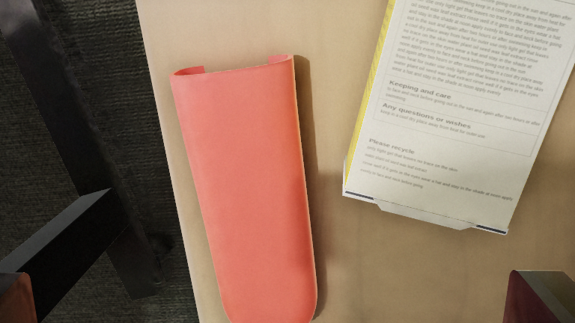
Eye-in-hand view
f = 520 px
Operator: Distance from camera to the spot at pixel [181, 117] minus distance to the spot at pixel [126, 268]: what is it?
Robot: Close to -0.85 m.
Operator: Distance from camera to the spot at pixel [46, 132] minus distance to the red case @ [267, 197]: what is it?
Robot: Close to 0.86 m.
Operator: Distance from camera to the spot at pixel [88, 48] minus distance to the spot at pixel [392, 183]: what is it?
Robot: Close to 0.82 m.
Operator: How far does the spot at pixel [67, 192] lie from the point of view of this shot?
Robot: Roughly 1.08 m from the viewpoint.
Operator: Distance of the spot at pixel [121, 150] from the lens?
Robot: Looks like 1.03 m.
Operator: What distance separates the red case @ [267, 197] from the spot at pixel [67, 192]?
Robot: It's about 1.01 m.
